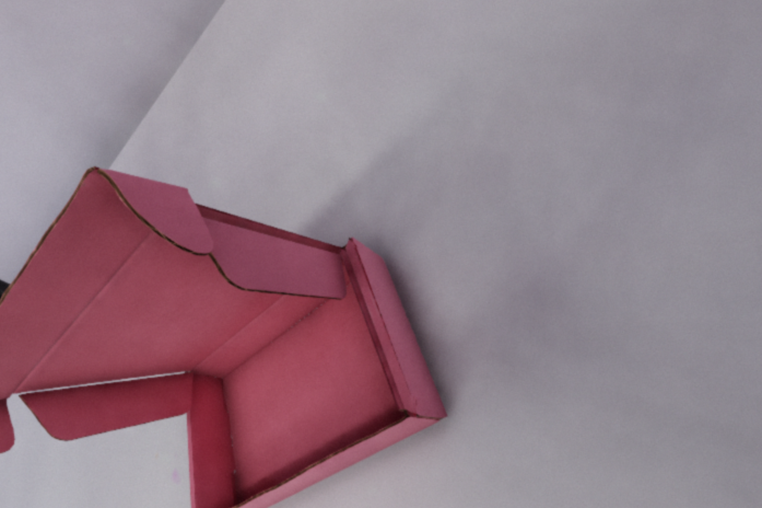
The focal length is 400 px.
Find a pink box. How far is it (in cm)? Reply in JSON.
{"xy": [248, 362], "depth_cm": 22.8}
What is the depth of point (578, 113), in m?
0.15
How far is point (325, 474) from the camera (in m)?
0.17
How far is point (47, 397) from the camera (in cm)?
15.9
